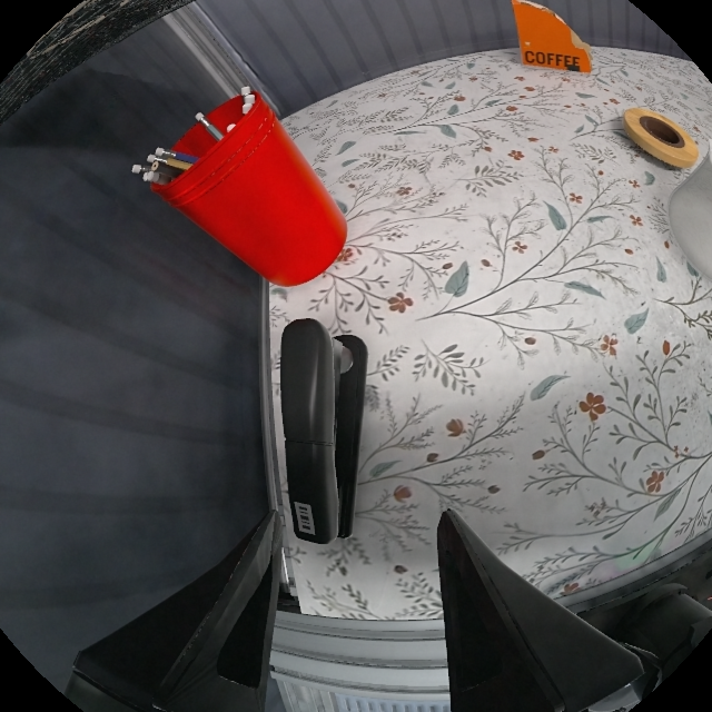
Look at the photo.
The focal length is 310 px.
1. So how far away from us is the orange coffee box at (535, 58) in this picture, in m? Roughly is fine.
0.25 m
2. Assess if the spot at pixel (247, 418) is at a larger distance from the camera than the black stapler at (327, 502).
yes
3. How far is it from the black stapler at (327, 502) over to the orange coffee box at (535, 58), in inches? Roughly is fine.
25 in
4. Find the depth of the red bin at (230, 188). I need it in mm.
169 mm
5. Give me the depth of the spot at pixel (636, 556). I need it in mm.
115 mm
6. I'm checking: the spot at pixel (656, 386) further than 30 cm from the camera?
no
